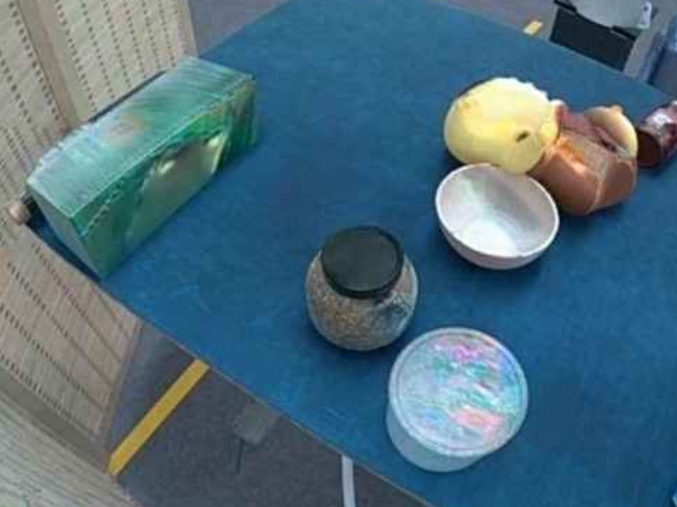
Looking at the spot at (38,340) and the green box at (177,171), the camera sits closer to the green box at (177,171).
From the camera, the spot at (650,140) is more distant than the plush toy at (600,168) by 9.9 centimeters.
The distance from the camera to the spot at (55,13) is 74.6 centimeters.
Weighing the spot at (7,452) against the spot at (659,61) for camera distance, the nearer is the spot at (7,452).
Of the spot at (102,259) and the spot at (13,321), the camera is closer to the spot at (102,259).
The green box at (177,171) and the plush toy at (600,168) sit about 42.4 centimeters from each other.
distance from the spot at (7,452) to the spot at (659,61) is roughly 115.7 centimeters
